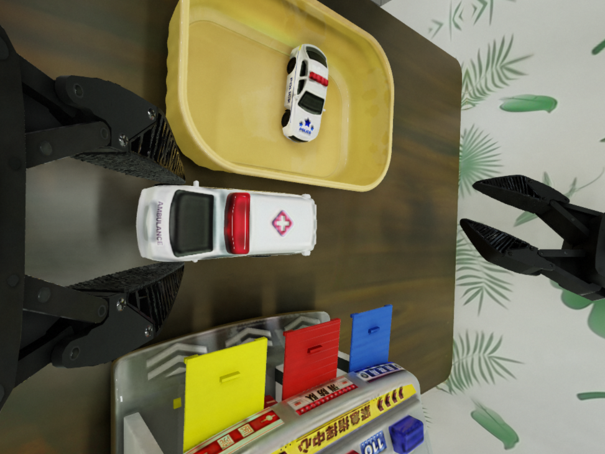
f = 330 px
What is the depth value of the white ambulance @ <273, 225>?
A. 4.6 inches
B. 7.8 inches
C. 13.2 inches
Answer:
B
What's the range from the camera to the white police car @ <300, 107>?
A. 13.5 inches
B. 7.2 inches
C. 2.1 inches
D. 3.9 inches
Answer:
A
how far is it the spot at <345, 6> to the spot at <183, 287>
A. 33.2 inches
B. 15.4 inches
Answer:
B
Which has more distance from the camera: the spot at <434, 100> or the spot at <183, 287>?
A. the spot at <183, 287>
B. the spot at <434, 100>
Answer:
B
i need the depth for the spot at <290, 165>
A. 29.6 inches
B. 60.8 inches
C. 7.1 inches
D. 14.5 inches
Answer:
D
